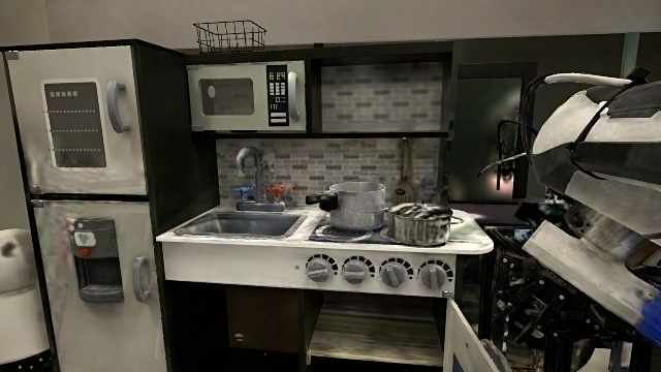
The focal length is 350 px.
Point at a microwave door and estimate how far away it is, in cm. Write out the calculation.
Position in the image: (241, 88)
Endpoints: (190, 98), (305, 95)
Size in the image = √((305 - 190)² + (98 - 95)²) = 115 px
Real size ≈ 27.3 cm
Depth = focal length × real size / size in the image = 350 × 27.3 / 115 = 83.1 cm
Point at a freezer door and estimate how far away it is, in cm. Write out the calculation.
Position in the image: (84, 118)
Endpoints: (69, 48), (84, 193)
Size in the image = √((84 - 69)² + (193 - 48)²) = 146 px
Real size ≈ 28.2 cm
Depth = focal length × real size / size in the image = 350 × 28.2 / 146 = 67.6 cm
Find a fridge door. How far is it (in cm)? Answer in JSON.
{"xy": [87, 273], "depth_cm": 79.1}
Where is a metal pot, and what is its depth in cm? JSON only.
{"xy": [418, 236], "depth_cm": 62.9}
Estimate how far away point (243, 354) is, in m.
1.031
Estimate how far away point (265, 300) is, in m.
1.019
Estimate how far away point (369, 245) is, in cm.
65.0
